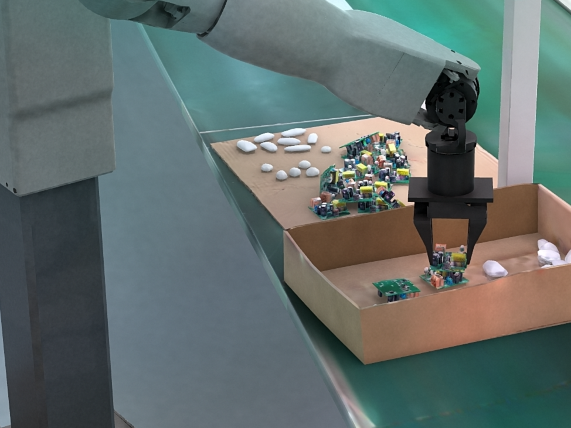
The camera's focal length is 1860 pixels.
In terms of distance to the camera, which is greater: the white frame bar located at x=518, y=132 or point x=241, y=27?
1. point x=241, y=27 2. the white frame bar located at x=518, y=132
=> 2
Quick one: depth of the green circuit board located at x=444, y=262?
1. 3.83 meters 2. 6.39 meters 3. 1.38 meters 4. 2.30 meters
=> 4
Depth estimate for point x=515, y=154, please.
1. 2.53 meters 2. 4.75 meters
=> 1
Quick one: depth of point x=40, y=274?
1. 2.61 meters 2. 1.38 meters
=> 1
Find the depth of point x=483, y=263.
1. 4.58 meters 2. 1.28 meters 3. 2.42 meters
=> 3
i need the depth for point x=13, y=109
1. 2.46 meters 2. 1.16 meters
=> 1
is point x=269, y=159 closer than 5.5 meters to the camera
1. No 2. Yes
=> 2
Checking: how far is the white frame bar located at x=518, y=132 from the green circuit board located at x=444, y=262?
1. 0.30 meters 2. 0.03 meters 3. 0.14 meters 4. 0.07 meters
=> 1
